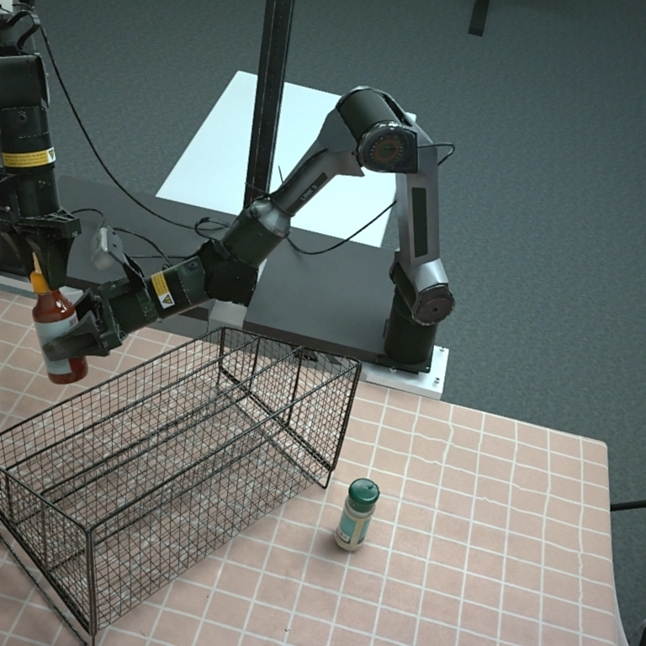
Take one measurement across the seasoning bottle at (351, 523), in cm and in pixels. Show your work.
True size ≈ 3.5 cm
Endpoints: (340, 520), (368, 529)
Size in the image = √((368 − 340)² + (529 − 520)²) = 29 px
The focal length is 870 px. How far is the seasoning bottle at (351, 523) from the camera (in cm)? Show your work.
Distance = focal length × true size ÷ size in the image = 870 × 3.5 ÷ 29 = 105.0 cm
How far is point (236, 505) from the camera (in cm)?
109.3
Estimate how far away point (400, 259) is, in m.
1.19
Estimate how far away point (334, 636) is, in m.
0.99
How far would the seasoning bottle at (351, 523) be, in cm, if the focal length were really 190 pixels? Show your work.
Distance = focal length × true size ÷ size in the image = 190 × 3.5 ÷ 29 = 22.9 cm
